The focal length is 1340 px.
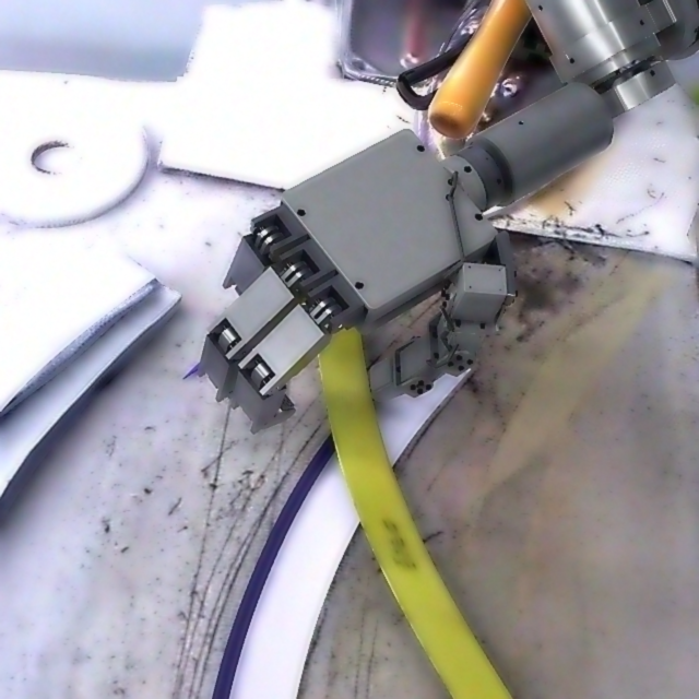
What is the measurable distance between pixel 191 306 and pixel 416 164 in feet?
0.783

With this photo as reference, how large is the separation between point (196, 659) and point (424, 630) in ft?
0.461

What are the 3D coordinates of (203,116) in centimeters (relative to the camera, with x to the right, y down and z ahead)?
(-12.1, -19.4, 111.4)

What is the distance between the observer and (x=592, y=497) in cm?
88.6

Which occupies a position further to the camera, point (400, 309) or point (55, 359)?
point (55, 359)

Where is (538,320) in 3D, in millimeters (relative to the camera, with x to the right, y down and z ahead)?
(139, -21, 986)

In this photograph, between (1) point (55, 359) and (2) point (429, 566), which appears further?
(1) point (55, 359)

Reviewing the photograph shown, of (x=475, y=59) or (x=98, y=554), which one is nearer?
(x=98, y=554)

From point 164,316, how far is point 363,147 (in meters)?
0.236

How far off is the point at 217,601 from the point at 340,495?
109 millimetres

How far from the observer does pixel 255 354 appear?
79.9 centimetres

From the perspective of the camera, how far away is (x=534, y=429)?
922 mm

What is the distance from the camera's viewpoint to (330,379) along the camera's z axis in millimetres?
916

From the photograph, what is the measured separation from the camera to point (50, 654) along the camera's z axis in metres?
0.813

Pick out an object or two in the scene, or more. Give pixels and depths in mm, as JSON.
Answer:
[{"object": "yellow curved strip", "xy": [359, 464], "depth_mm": 868}, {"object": "curved white fabric panel", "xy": [90, 296], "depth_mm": 944}]

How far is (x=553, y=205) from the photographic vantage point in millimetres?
1049

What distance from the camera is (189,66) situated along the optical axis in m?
1.164

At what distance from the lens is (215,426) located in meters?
0.924
